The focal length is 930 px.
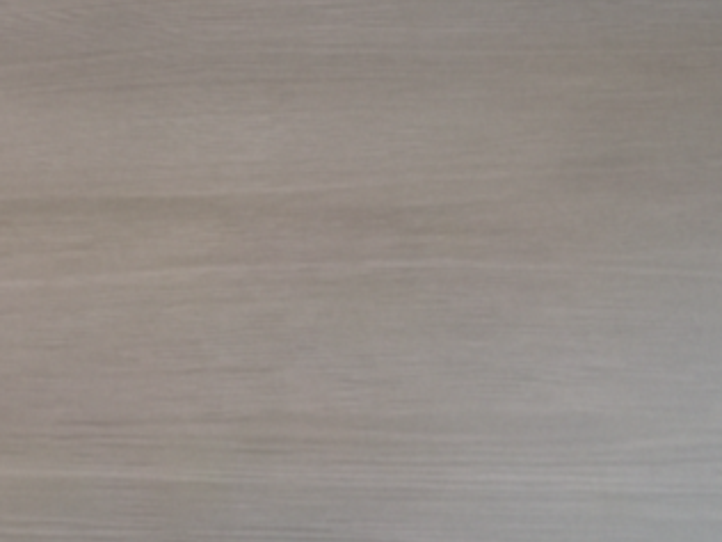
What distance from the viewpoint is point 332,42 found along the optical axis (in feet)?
1.198

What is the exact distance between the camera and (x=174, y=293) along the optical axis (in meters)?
0.284

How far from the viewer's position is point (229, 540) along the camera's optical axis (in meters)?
0.247

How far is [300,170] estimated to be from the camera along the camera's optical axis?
325 mm

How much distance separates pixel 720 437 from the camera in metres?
0.307

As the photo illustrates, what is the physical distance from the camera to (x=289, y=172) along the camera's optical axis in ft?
1.060

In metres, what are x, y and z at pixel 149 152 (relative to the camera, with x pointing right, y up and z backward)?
(-0.072, 0.041, -0.313)

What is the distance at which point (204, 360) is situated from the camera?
27.4 cm

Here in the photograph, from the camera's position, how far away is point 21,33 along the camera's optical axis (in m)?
0.330

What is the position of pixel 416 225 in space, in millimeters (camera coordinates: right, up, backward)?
(14, 15, -324)

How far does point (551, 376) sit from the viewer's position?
0.304 m
